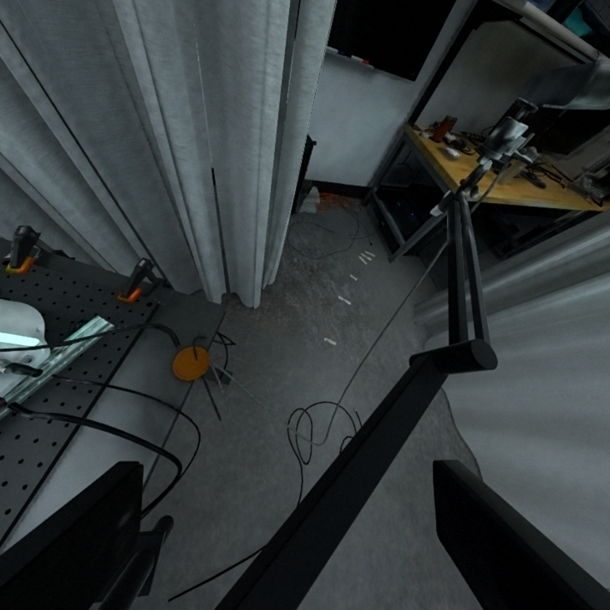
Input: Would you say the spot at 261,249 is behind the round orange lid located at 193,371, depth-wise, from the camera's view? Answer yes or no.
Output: yes
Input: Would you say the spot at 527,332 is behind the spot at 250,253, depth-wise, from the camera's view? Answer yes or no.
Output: yes
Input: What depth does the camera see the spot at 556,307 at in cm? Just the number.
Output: 97.9
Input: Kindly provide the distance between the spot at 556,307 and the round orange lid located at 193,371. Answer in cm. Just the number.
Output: 155.1
